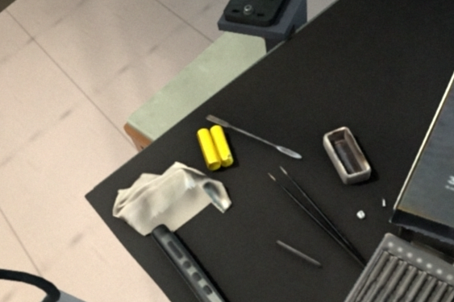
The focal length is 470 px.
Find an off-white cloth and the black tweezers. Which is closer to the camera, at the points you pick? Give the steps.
Off-white cloth: at (154, 200), depth ≈ 50.8 cm
Black tweezers: at (351, 252), depth ≈ 44.2 cm
Comparison: 44.2 < 50.8
Answer: black tweezers
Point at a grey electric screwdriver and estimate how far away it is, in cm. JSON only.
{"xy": [195, 276], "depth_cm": 45.3}
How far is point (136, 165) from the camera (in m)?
0.556
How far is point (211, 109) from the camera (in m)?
0.573
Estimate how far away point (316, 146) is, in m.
0.516
